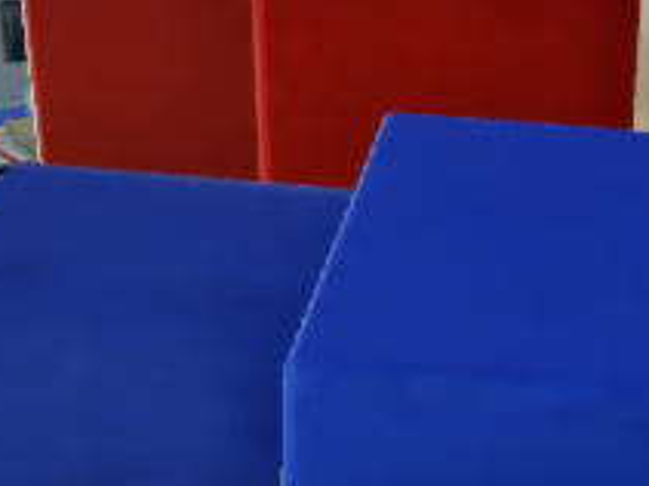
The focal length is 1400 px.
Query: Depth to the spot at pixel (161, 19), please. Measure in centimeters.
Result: Estimated at 12.6 centimeters.
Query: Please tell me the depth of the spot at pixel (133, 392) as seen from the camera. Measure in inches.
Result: Around 2.5 inches.
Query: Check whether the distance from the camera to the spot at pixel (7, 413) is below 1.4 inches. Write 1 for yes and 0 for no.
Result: 0
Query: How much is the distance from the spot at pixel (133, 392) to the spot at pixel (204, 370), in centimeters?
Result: Around 0.3 centimeters.
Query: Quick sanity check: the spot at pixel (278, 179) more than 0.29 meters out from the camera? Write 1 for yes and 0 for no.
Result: 0
